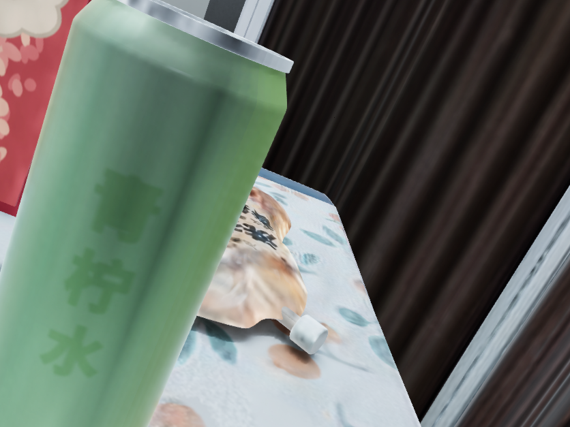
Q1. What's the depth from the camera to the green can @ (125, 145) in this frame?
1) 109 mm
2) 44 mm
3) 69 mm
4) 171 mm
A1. 1

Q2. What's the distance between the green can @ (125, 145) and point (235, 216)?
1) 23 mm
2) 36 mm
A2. 2

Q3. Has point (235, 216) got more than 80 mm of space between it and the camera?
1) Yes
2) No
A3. 1

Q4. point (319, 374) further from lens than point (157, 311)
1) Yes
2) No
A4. 1

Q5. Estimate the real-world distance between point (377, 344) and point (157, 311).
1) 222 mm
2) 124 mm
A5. 1

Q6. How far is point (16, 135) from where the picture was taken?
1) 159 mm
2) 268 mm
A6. 2

